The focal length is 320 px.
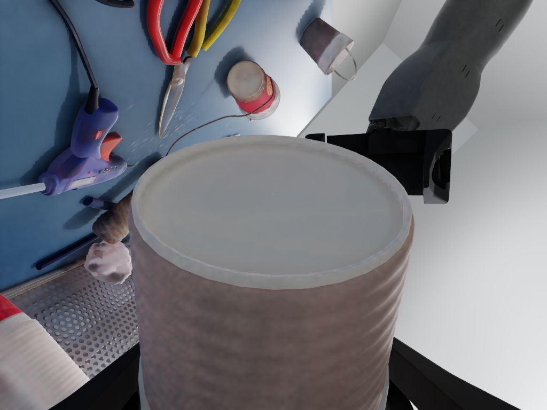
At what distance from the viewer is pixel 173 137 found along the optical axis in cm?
48.1

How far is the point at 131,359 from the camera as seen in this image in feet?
0.297

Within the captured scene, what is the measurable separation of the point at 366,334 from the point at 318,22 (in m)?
0.628

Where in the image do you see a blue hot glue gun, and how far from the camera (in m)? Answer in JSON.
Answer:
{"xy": [73, 168], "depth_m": 0.305}

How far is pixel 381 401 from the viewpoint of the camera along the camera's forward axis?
0.081m

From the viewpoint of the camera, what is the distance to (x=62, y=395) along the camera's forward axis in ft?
0.996

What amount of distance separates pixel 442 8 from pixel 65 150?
519mm

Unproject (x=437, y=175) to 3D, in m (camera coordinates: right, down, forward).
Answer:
(0.146, -0.026, 0.287)

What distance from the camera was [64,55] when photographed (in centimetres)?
23.3

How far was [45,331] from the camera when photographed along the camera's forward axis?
0.339 meters

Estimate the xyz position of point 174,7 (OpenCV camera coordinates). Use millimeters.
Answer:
(-87, -174, 285)

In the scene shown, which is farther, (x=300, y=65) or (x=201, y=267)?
(x=300, y=65)

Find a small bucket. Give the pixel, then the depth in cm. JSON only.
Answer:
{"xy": [336, 46], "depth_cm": 56.3}

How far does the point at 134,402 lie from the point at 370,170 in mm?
93

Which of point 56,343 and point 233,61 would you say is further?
point 233,61

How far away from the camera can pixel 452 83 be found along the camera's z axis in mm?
416

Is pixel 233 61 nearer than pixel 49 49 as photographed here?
No

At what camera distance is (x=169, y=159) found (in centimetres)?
7.4

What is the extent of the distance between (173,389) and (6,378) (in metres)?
0.340

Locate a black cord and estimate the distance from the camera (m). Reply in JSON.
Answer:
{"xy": [86, 68], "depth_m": 0.245}
